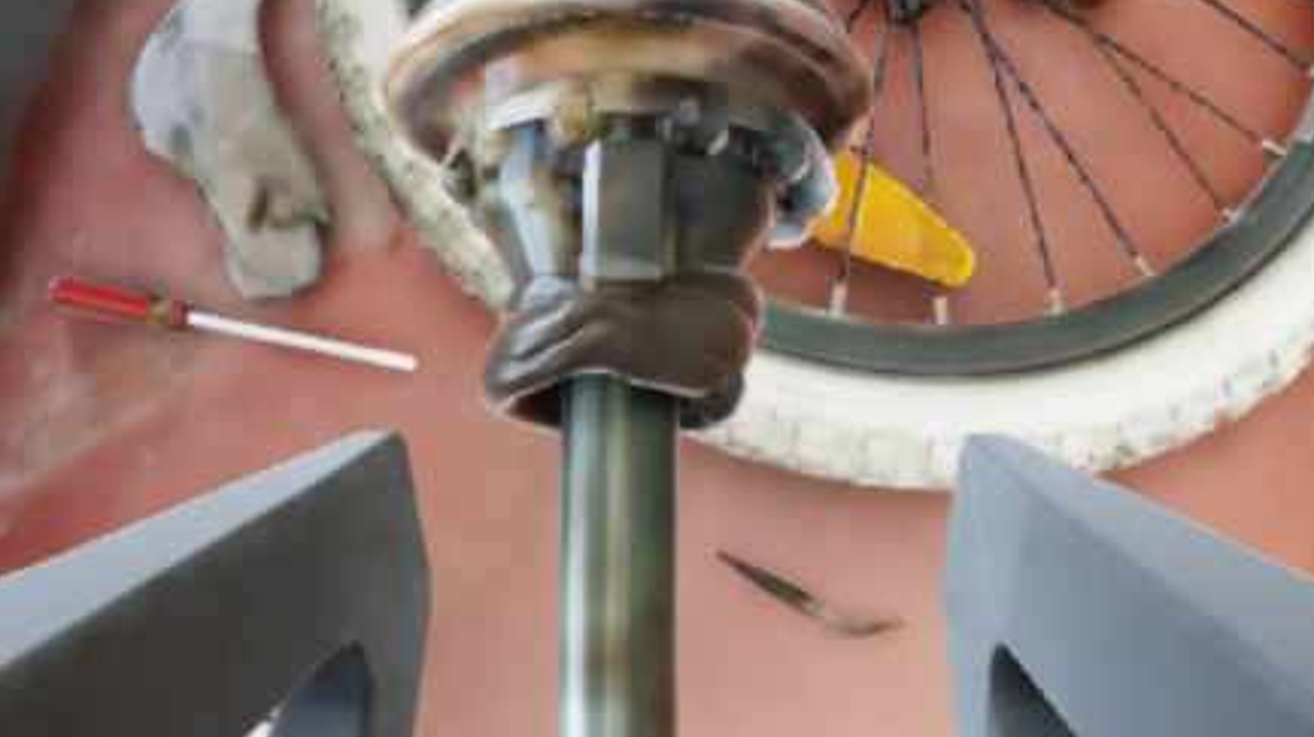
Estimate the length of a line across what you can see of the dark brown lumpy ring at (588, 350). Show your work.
Actual size ≈ 2.0 cm
Edge pixels: (489, 352), (755, 347)
Size in pixels = √((755 - 489)² + (352 - 347)²) = 266 px
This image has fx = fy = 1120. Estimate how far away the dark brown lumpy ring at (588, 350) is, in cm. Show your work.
Depth = focal length × actual size / size in pixels = 1120 × 2.0 / 266 = 8.4 cm
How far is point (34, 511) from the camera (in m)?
0.343
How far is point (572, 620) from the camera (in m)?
0.081
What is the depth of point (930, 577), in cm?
33.7
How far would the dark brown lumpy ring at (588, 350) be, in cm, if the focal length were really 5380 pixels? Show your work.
Depth = focal length × actual size / size in pixels = 5380 × 2.0 / 266 = 40.5 cm
